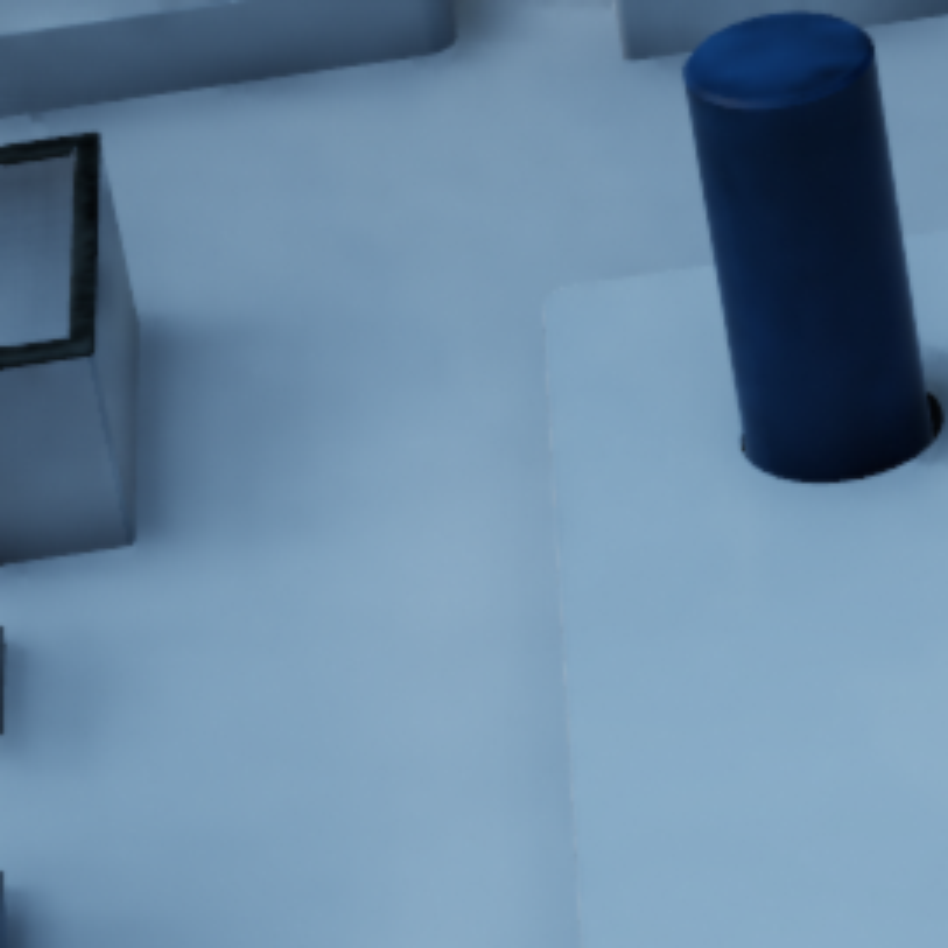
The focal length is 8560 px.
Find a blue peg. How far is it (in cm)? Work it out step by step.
Pixel: (802, 351)
Opposite edges: (770, 14), (848, 482)
Size in the image = √((848 − 770)² + (482 − 14)²) = 474 px
True size ≈ 4.0 cm
Depth = focal length × true size / size in the image = 8560 × 4.0 / 474 = 72.2 cm
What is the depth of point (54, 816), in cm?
71.4
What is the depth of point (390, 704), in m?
0.722
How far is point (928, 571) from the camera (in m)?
0.704
